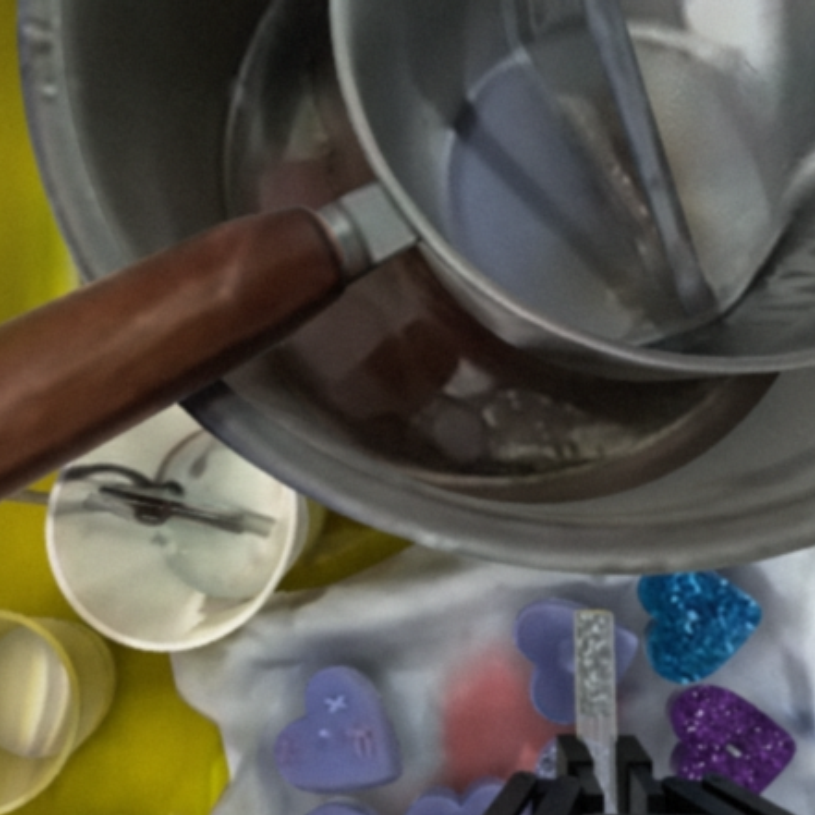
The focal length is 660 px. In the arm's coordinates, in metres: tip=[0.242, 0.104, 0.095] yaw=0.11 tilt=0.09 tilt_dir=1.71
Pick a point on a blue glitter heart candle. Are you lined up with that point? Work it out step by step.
Blue glitter heart candle: at (693, 629)
Going straight down, the gripper lands at: (585, 750)
Gap right in the picture ≈ 0.034 m
Gap up in the picture ≈ 0.035 m
Picture right, in the arm's axes = (cos(yaw), sin(yaw)) = (cos(0.11), sin(0.11)) = (0.994, 0.110)
Picture up, in the arm's axes = (-sin(yaw), cos(yaw)) = (-0.110, 0.994)
Move = gap right · picture right + gap up · picture up = 0.034 · (0.994, 0.110) + 0.035 · (-0.110, 0.994) = (0.030, 0.039) m
Goal = tip + move = (0.242, 0.104) + (0.030, 0.039) = (0.272, 0.143) m
Length of the move = √(0.030² + 0.039²) = 0.049 m
Lined up (within 0.02 m)? 0.049 ≥ 0.02, so no
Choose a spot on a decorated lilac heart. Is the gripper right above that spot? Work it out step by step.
Decorated lilac heart: at (340, 760)
Going straight down, the gripper lands at: (585, 750)
Gap right in the picture ≈ -0.074 m
Gap up in the picture ≈ -0.004 m
Picture right, in the arm's axes = (cos(yaw), sin(yaw)) = (cos(0.11), sin(0.11)) = (0.994, 0.110)
Picture up, in the arm's axes = (-sin(yaw), cos(yaw)) = (-0.110, 0.994)
Move = gap right · picture right + gap up · picture up = -0.074 · (0.994, 0.110) + (-0.004) · (-0.110, 0.994) = (-0.073, -0.012) m
Goal = tip + move = (0.242, 0.104) + (-0.073, -0.012) = (0.169, 0.092) m
Length of the move = √((-0.073)² + (-0.012)²) = 0.074 m
Lined up (within 0.02 m)? 0.074 ≥ 0.02, so no
